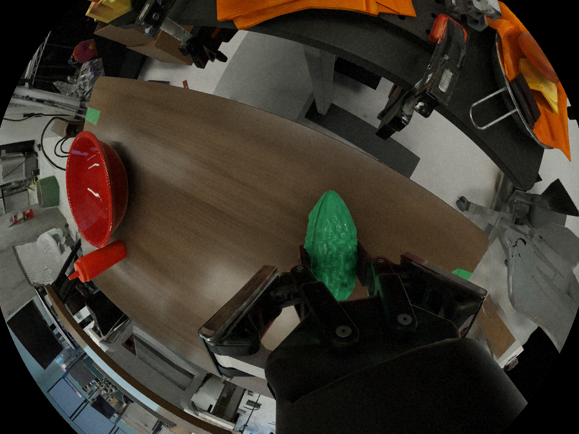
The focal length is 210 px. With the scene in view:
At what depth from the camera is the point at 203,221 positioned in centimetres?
21.5

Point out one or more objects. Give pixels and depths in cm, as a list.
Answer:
- metal strainer (470, 108): 9.4 cm
- red squeeze bottle (91, 268): 18.7 cm

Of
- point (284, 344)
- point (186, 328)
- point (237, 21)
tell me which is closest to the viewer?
point (284, 344)

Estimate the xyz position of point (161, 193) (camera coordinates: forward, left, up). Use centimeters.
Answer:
(21.6, 15.3, 2.8)

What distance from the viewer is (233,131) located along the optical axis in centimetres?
18.3

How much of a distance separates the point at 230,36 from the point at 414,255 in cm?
35.6

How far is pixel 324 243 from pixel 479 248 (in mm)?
197

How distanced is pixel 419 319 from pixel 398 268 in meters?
0.050

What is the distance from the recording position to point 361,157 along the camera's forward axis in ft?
0.557

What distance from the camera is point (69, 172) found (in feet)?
0.607

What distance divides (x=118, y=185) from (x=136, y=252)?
11.8 cm

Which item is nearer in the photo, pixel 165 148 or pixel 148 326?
pixel 165 148

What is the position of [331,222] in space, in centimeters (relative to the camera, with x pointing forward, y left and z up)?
(13.5, -2.8, -0.4)

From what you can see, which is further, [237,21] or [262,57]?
[262,57]

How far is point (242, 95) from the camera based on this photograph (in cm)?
63.2

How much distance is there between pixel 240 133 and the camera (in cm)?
18.2

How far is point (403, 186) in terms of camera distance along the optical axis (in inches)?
6.67

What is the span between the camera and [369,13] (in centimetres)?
9.5
